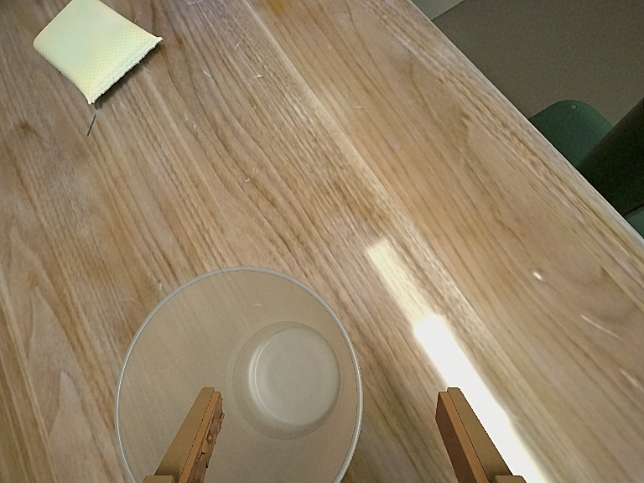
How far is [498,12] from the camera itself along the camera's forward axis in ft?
4.28

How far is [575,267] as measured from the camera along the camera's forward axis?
0.22 metres

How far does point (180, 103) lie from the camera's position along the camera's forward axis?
309 millimetres

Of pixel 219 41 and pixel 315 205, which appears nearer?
pixel 315 205

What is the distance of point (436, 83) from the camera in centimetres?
27.5

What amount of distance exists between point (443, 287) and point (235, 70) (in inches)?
9.40

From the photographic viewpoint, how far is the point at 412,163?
10.24 inches

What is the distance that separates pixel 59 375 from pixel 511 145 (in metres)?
0.35

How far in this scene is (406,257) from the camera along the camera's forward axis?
24.3 centimetres

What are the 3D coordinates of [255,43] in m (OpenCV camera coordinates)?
(-0.056, -0.167, 0.314)

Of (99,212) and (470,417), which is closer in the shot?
(470,417)

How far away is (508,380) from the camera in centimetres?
21.4

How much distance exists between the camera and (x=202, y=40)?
12.76 inches

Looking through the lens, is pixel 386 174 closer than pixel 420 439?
No

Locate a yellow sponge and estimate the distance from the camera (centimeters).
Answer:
(101, 33), 31.6 centimeters

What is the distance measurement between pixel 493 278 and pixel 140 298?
23.9 centimetres

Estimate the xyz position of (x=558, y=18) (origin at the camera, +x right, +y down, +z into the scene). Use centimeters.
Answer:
(80.1, -75.6, 125.9)

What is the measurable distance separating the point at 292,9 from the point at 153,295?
260 millimetres
